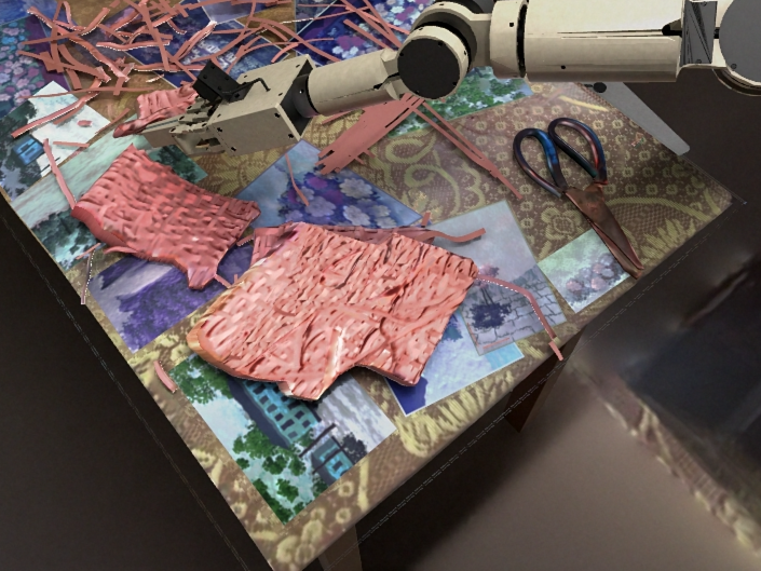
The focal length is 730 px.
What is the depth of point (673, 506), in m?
1.381
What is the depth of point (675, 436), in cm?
145.0
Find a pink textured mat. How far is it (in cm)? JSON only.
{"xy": [150, 212], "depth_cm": 77.5}
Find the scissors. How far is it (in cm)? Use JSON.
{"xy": [607, 220], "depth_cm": 78.9}
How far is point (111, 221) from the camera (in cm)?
75.9
